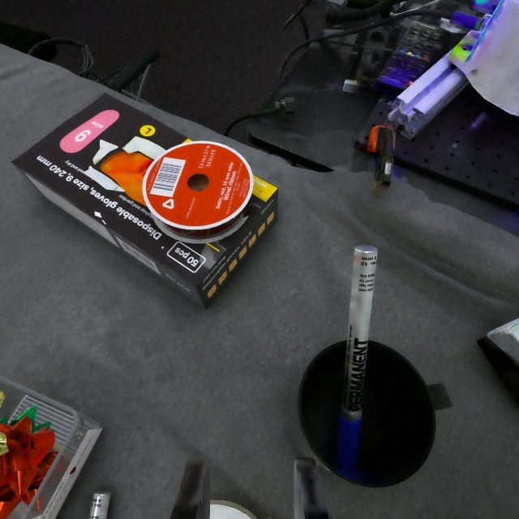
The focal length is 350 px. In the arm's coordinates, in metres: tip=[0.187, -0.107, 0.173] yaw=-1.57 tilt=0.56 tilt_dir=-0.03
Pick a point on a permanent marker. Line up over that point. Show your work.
Permanent marker: at (365, 263)
Going straight down, the gripper lands at: (252, 454)
Error right in the picture ≈ 0.062 m
Error up in the picture ≈ 0.101 m
Picture right, in the arm's axes = (cos(yaw), sin(yaw)) = (cos(-1.57), sin(-1.57)) = (0.001, -1.000)
Picture up, in the arm's axes = (-sin(yaw), cos(yaw)) = (1.000, 0.001)
Move = error right × picture right + error up × picture up = 0.062 × (0.001, -1.000) + 0.101 × (1.000, 0.001) = (0.101, -0.062) m
New position = tip + move = (0.187, -0.107) + (0.101, -0.062) = (0.288, -0.169) m
Distance to move = √(0.101² + (-0.062)²) = 0.119 m
Lined up already (within 0.02 m)? 0.119 ≥ 0.02, so no
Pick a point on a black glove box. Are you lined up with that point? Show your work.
Black glove box: at (105, 192)
Going straight down, the gripper lands at: (252, 454)
Error right in the picture ≈ -0.145 m
Error up in the picture ≈ 0.225 m
Picture right, in the arm's axes = (cos(yaw), sin(yaw)) = (cos(-1.57), sin(-1.57)) = (0.001, -1.000)
Picture up, in the arm's axes = (-sin(yaw), cos(yaw)) = (1.000, 0.001)
Move = error right × picture right + error up × picture up = -0.145 × (0.001, -1.000) + 0.225 × (1.000, 0.001) = (0.225, 0.145) m
New position = tip + move = (0.187, -0.107) + (0.225, 0.145) = (0.412, 0.038) m
Distance to move = √(0.225² + 0.145²) = 0.268 m
Lined up (within 0.02 m)? 0.268 ≥ 0.02, so no
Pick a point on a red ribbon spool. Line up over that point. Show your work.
Red ribbon spool: at (194, 172)
Going straight down, the gripper lands at: (252, 454)
Error right in the picture ≈ -0.056 m
Error up in the picture ≈ 0.231 m
Picture right, in the arm's axes = (cos(yaw), sin(yaw)) = (cos(-1.57), sin(-1.57)) = (0.001, -1.000)
Picture up, in the arm's axes = (-sin(yaw), cos(yaw)) = (1.000, 0.001)
Move = error right × picture right + error up × picture up = -0.056 × (0.001, -1.000) + 0.231 × (1.000, 0.001) = (0.231, 0.056) m
New position = tip + move = (0.187, -0.107) + (0.231, 0.056) = (0.418, -0.051) m
Distance to move = √(0.231² + 0.056²) = 0.238 m
Lined up already (within 0.02 m)? 0.238 ≥ 0.02, so no
